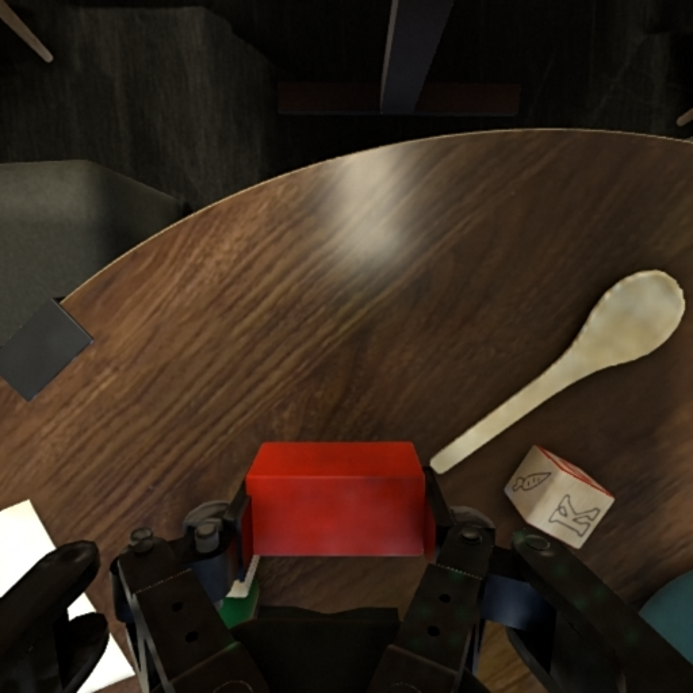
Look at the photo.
**Question:** Left or right: where is the cream spoon located at 636,309 relative to the jaws?
a) left b) right
**Answer:** b)

**Question:** If we only count the gripper's forward direction, how far is the cream spoon located at 636,309 from the fingertips?
a) 0.087 m b) 0.047 m c) 0.160 m
**Answer:** b)

